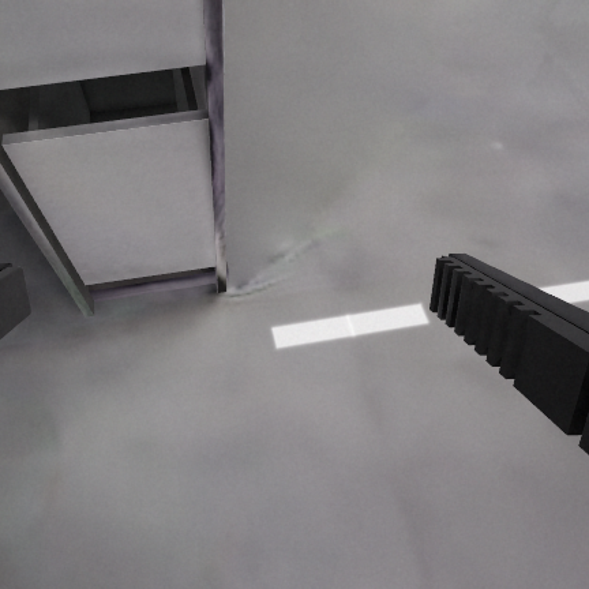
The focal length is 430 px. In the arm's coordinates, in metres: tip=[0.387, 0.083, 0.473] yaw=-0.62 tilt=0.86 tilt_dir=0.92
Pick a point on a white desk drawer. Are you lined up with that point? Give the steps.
White desk drawer: at (137, 130)
Spot straight below the gripper: (230, 492)
Offset right in the picture ≈ -0.090 m
Offset up in the picture ≈ 0.295 m
Picture right, in the arm's axes = (cos(yaw), sin(yaw)) = (cos(-0.62), sin(-0.62)) = (0.814, -0.581)
Picture up, in the arm's axes = (-sin(yaw), cos(yaw)) = (0.581, 0.814)
Move = offset right × picture right + offset up × picture up = -0.090 × (0.814, -0.581) + 0.295 × (0.581, 0.814) = (0.098, 0.292) m
Target = tip + move = (0.387, 0.083) + (0.098, 0.292) = (0.485, 0.375) m
Length of the move = √(0.098² + 0.292²) = 0.308 m
Lined up (within 0.02 m)? 0.308 ≥ 0.02, so no
